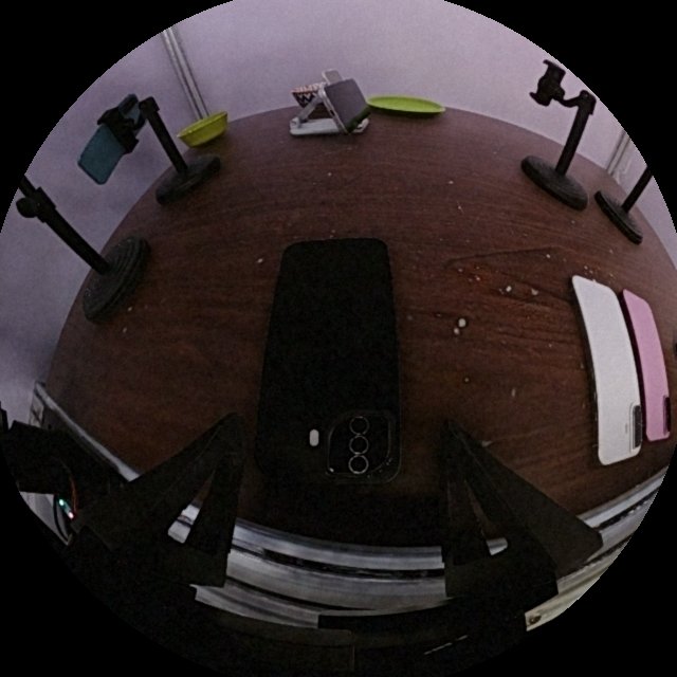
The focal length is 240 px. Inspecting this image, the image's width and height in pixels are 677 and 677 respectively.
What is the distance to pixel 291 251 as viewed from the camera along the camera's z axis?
156 millimetres

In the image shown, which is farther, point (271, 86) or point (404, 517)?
point (271, 86)

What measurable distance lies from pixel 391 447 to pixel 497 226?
7.55 inches

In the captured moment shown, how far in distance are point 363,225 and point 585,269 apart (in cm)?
21.6

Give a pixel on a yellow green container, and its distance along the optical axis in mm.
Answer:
(193, 133), 281 mm

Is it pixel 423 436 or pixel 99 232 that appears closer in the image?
pixel 423 436

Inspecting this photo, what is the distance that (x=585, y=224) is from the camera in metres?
0.16

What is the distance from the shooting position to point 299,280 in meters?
0.14

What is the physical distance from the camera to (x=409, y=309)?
0.454ft

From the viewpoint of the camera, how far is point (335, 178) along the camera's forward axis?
20.4 centimetres

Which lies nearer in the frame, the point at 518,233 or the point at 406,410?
the point at 406,410

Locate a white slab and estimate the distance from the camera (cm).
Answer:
(611, 372), 9.4 cm

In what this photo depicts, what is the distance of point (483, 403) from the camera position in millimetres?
112

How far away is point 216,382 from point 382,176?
229 millimetres

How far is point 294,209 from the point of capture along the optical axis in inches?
7.40

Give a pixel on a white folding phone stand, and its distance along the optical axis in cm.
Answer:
[325,127], 25.8 cm

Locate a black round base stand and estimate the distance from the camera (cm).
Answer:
[567, 184], 16.6 cm

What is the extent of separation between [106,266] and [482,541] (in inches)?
14.10

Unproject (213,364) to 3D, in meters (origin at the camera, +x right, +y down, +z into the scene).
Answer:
(-0.078, 0.016, 0.138)

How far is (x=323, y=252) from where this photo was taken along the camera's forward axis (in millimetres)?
152

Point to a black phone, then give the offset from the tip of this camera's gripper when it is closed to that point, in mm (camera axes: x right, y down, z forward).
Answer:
(322, 385), offset (-9, -15, 22)

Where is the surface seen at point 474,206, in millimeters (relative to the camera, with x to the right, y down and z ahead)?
(122, -118, 173)
